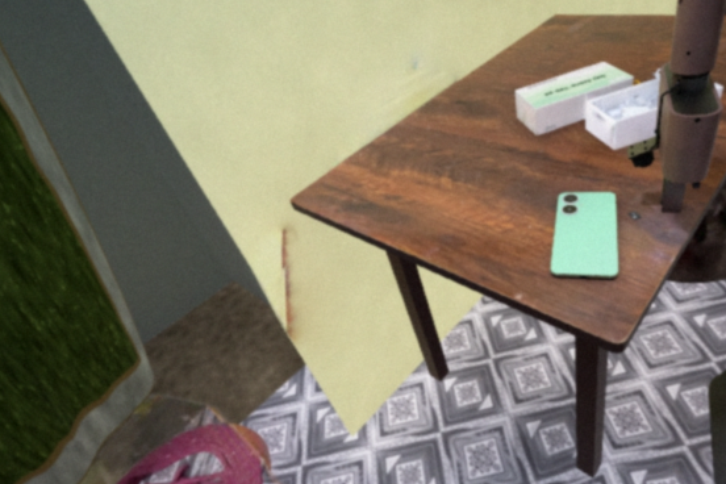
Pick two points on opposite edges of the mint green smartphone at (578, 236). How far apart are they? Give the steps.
True size: about 7.7 cm
Edge pixels: (553, 236), (616, 236)
Size in the image = 616 - 553 = 63 px
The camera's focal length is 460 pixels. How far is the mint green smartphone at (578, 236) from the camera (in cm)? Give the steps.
Distance = focal length * true size / size in the image = 460 * 7.7 / 63 = 56.2 cm
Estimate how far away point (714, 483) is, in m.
0.967
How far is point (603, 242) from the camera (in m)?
0.585
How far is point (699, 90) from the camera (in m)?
0.499
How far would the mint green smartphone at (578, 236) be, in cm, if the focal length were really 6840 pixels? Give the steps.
Distance = focal length * true size / size in the image = 6840 * 7.7 / 63 = 836.0 cm
